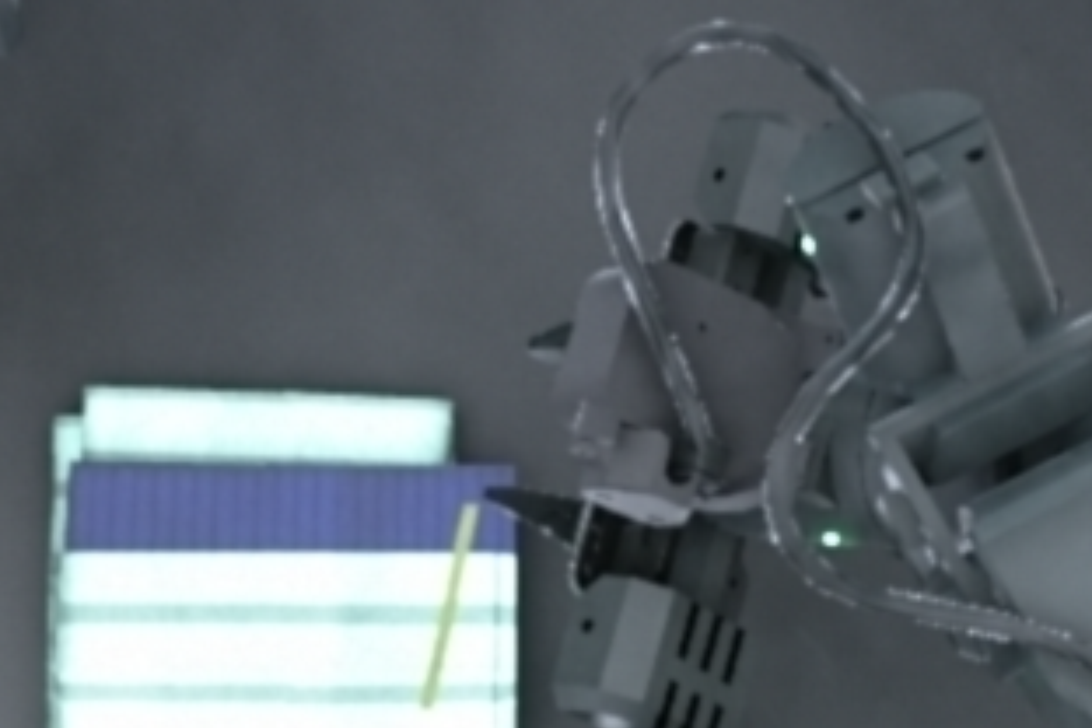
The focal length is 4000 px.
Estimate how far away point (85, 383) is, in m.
1.409
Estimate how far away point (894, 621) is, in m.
1.408
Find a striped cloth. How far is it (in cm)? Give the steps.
Location: (365, 582)
Opposite edges: (49, 661), (514, 671)
Size in pixels = √((514 − 49)² + (671 − 661)²) = 465 px
Physical size ≈ 15.7 cm
Depth = focal length × physical size / size in pixels = 4000 × 15.7 / 465 = 135.1 cm
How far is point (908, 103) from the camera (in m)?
1.077
